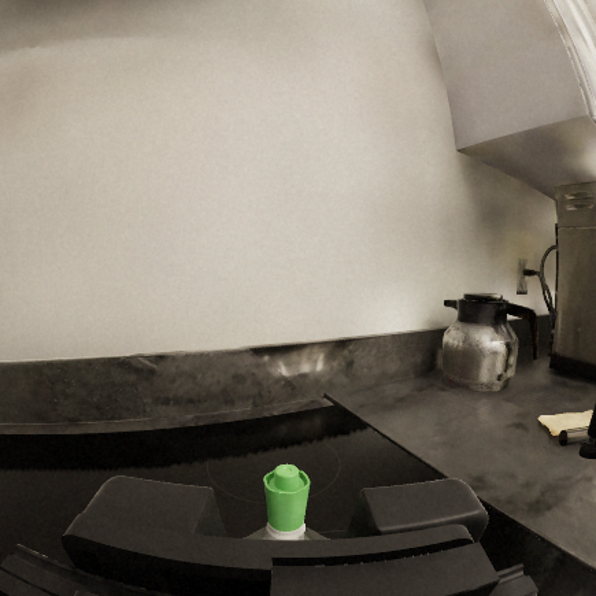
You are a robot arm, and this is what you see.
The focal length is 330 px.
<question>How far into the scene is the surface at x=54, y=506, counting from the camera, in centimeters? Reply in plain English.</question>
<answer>Relative to the camera, the surface at x=54, y=506 sits at a depth of 20.1 centimeters.</answer>
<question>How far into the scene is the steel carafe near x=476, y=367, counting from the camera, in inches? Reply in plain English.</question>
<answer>The steel carafe near x=476, y=367 sits 20.3 inches from the camera.</answer>
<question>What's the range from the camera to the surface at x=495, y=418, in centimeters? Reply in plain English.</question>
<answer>Seen from the camera, the surface at x=495, y=418 lies at a depth of 40.7 centimeters.</answer>
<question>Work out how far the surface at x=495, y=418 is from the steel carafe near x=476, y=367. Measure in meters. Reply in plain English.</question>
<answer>Taking depth into account, the surface at x=495, y=418 and the steel carafe near x=476, y=367 are 0.124 meters apart.</answer>
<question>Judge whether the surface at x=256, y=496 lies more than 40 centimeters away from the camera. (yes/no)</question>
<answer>no</answer>
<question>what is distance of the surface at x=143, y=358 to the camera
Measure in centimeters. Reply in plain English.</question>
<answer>From the viewpoint of this photo, the surface at x=143, y=358 is 42.7 centimeters away.</answer>
